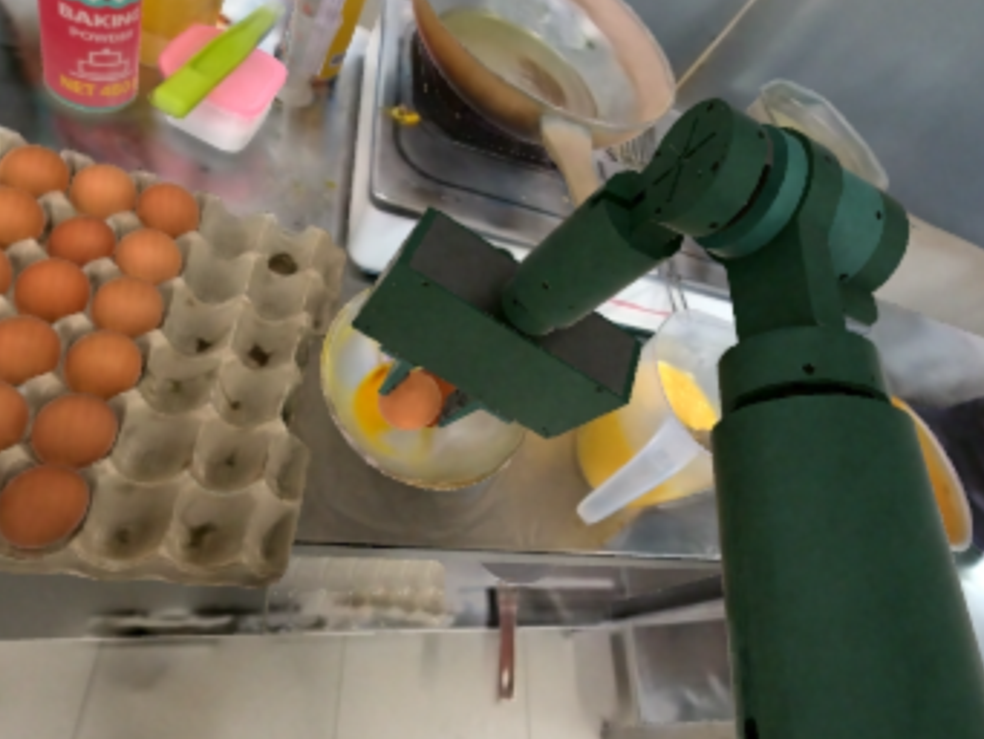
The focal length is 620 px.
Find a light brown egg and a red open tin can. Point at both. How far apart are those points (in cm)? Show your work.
Light brown egg: pixel (405, 402), depth: about 46.2 cm
Red open tin can: pixel (88, 27), depth: about 50.4 cm
Gap across the image: about 39.6 cm
Depth gap = 50.4 - 46.2 = 4.2 cm
Distance = sqrt(gap across the image^2 + depth gap^2) = sqrt(39.6^2 + 4.2^2) = 39.8 cm
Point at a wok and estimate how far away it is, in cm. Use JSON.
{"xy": [500, 10], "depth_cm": 74.8}
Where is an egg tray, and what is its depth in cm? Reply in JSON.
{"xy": [214, 477], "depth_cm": 46.4}
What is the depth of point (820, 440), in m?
0.168
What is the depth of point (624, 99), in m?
0.736
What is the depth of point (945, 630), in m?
0.143
